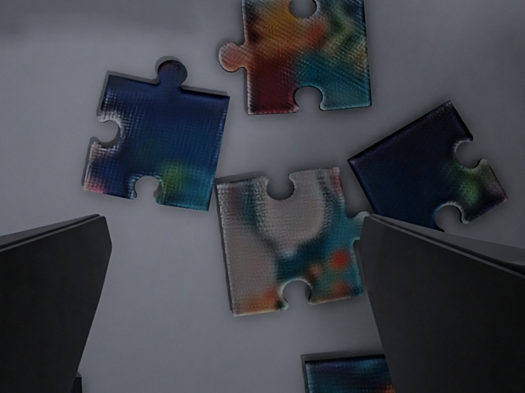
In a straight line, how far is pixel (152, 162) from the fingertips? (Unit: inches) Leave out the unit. 3.0
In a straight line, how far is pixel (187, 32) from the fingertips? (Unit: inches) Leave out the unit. 4.0
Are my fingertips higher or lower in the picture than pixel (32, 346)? higher
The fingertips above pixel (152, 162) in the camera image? no
